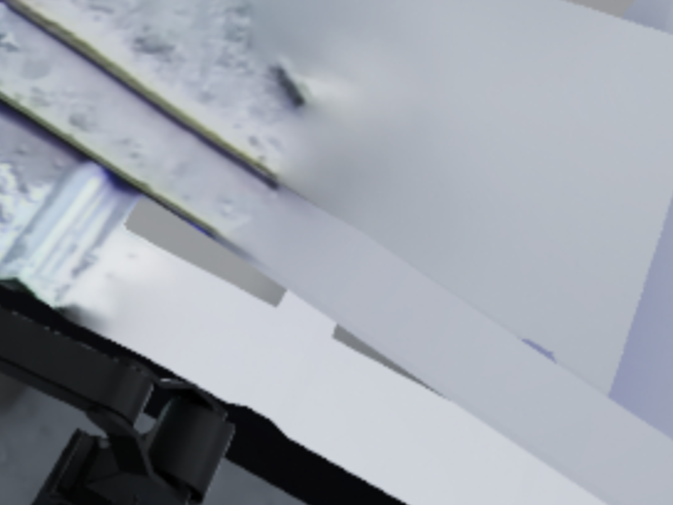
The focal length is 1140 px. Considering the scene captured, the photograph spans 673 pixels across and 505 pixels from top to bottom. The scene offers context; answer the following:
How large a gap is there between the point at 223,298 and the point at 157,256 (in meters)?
0.088

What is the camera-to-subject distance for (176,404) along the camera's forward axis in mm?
906

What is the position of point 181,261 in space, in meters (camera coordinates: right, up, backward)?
(-0.170, -0.010, -1.249)

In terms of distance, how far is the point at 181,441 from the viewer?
34.84 inches

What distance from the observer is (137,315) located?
1.205 meters

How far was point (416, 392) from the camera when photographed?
1.248 metres

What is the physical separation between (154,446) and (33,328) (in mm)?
135

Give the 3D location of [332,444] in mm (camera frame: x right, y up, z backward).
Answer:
(-6, -196, -1197)

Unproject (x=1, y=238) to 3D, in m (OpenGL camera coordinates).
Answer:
(-0.356, 0.013, -1.180)

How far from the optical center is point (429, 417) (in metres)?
1.239

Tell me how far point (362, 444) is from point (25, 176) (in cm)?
46.2

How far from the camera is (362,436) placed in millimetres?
1209

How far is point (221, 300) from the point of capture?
1.237m

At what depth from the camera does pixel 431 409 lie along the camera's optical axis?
4.080 ft

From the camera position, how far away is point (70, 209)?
1210 millimetres
